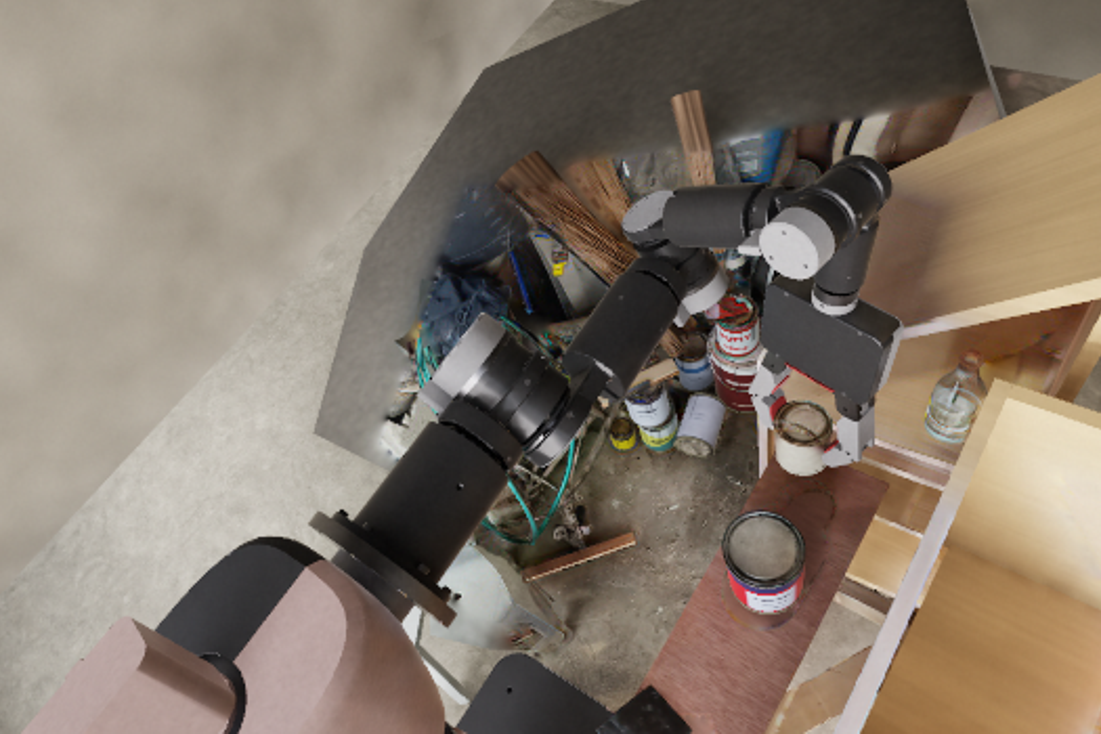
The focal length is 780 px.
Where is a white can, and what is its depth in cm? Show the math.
Location: (697, 418)
Edges: (691, 456), (711, 396)
Span in the image = √((711 - 691)² + (456 - 396)²) = 63 px
Real span ≈ 17.1 cm
Distance from the camera = focal length · real span / span in the image = 780 · 17.1 / 63 = 211.7 cm
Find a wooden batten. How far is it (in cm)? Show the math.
Location: (623, 544)
Edges: (522, 577), (635, 538)
Span in the image = √((635 - 522)² + (577 - 538)²) = 120 px
Real span ≈ 31.1 cm
Distance from the camera = focal length · real span / span in the image = 780 · 31.1 / 120 = 202.2 cm
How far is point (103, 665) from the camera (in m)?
0.462
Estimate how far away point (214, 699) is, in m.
0.469
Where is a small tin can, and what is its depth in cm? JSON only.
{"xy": [800, 460], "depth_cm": 102.3}
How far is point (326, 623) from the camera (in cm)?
62.0
